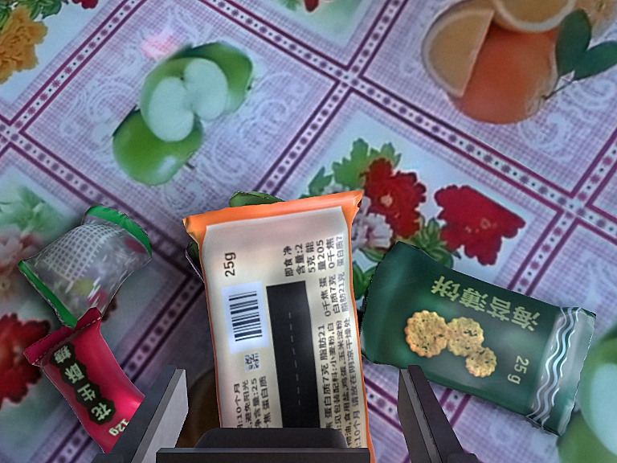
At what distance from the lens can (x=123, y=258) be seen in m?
0.212

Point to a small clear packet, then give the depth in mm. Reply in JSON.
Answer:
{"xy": [100, 252], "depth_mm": 208}

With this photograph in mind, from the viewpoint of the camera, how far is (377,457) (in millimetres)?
203

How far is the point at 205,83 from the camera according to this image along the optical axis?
0.810 ft

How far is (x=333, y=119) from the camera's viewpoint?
24.2 centimetres

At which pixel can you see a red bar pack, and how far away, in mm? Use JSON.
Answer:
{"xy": [97, 383], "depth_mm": 193}

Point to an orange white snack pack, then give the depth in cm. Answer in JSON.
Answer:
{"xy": [289, 333], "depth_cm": 17.9}

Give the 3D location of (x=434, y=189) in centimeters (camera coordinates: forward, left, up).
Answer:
(23.2, -6.2, 2.1)

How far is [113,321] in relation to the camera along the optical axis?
0.714 ft

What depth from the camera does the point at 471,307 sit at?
208 mm

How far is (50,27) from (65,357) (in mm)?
180

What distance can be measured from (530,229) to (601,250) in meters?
0.031

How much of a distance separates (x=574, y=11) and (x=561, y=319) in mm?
141

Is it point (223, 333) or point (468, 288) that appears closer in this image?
point (223, 333)

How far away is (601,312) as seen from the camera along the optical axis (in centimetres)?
21.4

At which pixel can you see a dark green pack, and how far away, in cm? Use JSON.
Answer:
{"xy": [399, 323], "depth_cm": 21.0}

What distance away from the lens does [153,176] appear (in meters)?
0.234

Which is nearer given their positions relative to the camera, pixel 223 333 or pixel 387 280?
pixel 223 333

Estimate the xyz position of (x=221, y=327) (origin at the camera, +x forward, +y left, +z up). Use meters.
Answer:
(0.176, 0.032, -0.036)

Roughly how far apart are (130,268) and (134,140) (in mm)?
67

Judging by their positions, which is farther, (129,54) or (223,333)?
(129,54)
